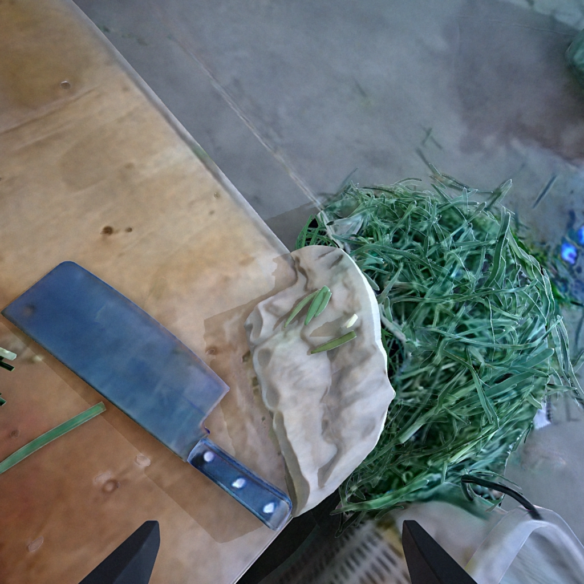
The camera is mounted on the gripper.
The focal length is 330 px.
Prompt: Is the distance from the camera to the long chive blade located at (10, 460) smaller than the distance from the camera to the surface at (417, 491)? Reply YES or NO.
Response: YES

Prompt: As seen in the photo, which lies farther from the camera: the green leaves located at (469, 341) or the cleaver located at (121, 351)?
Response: the green leaves

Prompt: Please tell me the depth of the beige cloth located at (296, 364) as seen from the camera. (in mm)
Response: 286 mm

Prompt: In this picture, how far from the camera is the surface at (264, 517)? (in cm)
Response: 26 cm

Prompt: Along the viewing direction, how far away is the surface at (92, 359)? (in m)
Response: 0.26 m

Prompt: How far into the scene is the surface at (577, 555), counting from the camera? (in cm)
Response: 35 cm

